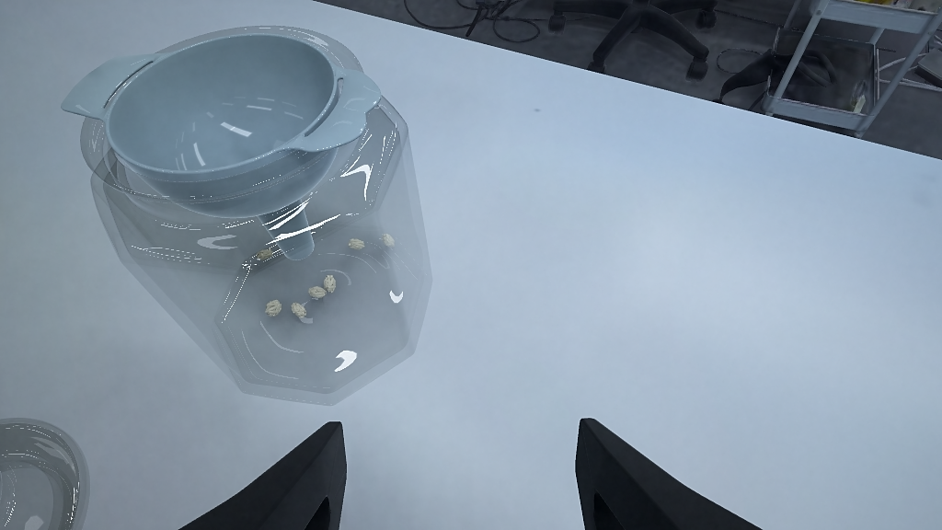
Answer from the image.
**Can you confirm the jaws are lined up with the spot at pixel x=579, y=125 to within 2 inches?
[A] Yes
[B] No**
B

**how far is the hand from the blue-grey plastic funnel at x=200, y=122 at the finger tips
[A] 7 inches
[B] 13 inches**
A

**In this wrist-cam shot, should you move up or down to point straight at the clear jar at x=241, y=269?
[A] down
[B] up**
B

**Which way must you shift to be aligned with the clear jar at x=241, y=269: left or right?
[A] left
[B] right**
A

**Which direction, left or right, aligns the end effector with the spot at pixel x=371, y=46?
[A] left
[B] right**
A

**How far are the tips of the gripper jaws from the spot at pixel x=27, y=350?
[A] 12 inches
[B] 6 inches
[C] 24 inches**
A

**I need the approach-axis distance from the fingertips to the clear jar at x=241, y=269.**
3 inches

